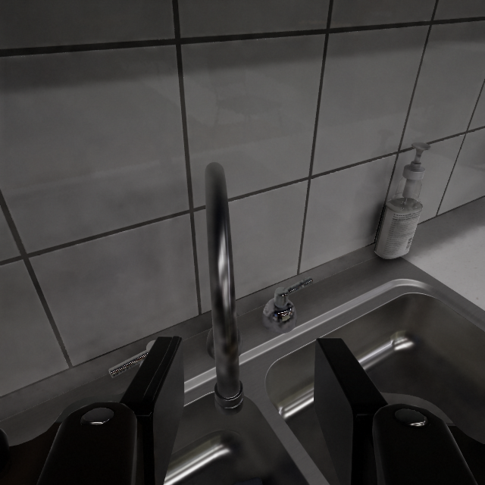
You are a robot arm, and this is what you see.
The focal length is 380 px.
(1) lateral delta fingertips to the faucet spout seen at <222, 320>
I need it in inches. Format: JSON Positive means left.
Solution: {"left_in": 0.6}
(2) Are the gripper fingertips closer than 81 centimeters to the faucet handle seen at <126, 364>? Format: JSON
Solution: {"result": true}
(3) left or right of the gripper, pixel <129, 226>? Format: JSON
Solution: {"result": "left"}
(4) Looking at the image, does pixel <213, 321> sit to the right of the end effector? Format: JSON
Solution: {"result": false}
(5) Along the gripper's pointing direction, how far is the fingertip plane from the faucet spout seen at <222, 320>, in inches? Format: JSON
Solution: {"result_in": 5.3}
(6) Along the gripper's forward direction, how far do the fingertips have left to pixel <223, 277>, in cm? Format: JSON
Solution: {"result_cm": 13.8}
